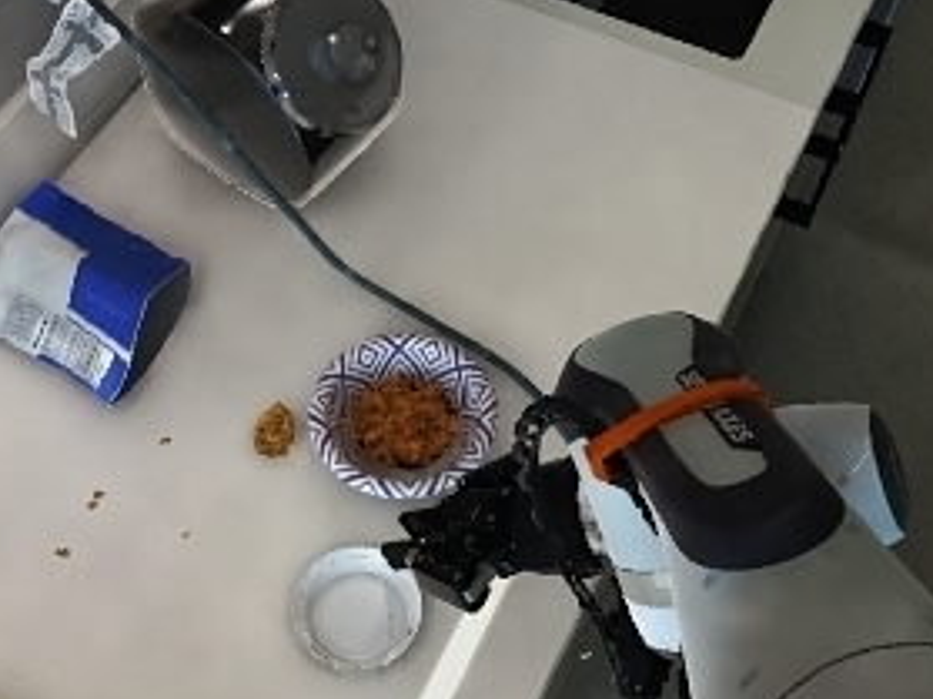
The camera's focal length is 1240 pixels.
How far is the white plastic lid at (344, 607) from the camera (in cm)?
90.5
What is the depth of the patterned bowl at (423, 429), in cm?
96.1
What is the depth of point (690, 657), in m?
0.444
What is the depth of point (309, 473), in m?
0.978
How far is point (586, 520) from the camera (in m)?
0.738
